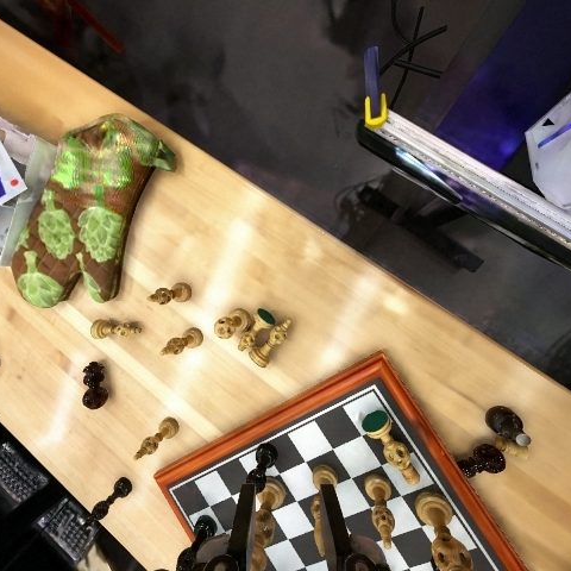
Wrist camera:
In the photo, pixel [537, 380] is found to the right of the gripper.
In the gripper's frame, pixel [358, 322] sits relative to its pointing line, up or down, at 3 inches up.
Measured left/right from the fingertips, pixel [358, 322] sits 4 inches right.
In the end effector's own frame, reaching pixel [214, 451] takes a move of 4 inches left, 4 inches down and 9 inches forward.
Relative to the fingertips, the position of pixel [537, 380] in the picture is higher.
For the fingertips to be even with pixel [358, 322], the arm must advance 7 inches.
